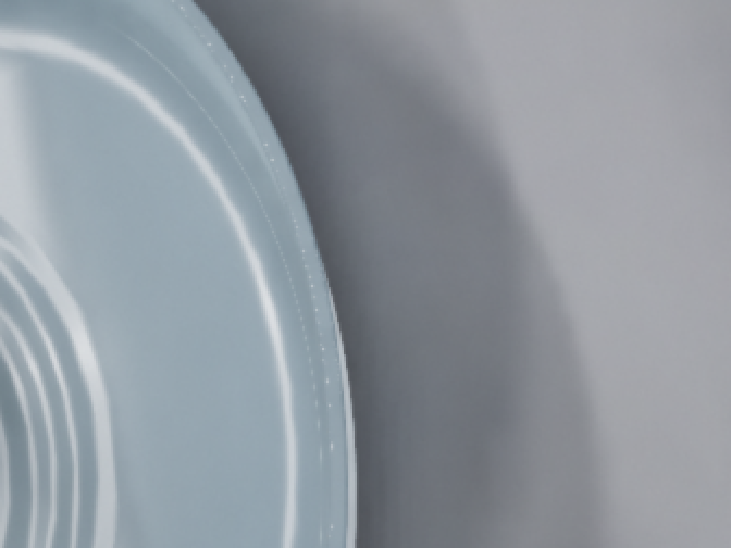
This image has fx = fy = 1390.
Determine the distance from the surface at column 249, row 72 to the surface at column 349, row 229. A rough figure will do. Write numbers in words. Three centimetres
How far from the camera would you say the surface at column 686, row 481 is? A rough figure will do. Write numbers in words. Fifteen centimetres
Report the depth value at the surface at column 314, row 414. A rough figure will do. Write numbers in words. Seventeen centimetres
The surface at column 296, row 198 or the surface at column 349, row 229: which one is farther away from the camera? The surface at column 349, row 229
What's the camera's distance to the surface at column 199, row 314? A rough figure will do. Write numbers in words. Eighteen centimetres
